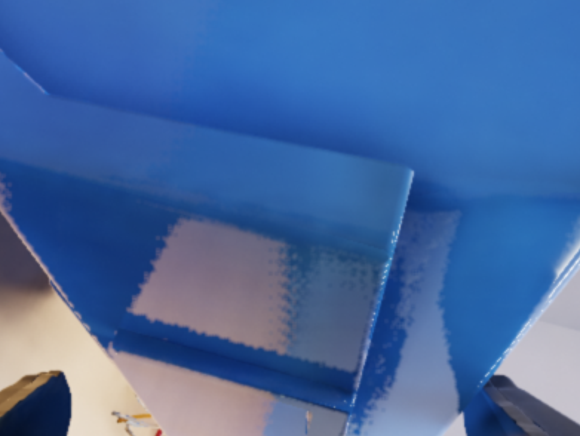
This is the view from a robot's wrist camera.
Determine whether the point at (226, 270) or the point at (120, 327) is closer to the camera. the point at (226, 270)
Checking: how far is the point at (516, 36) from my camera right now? 7.6 cm
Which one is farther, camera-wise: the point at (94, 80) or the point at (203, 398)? the point at (203, 398)
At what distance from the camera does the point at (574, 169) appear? 6.8 cm
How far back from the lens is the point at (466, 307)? 9.1 cm
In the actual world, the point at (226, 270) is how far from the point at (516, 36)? 4.0 cm
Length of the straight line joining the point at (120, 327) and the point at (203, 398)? 2.6 cm
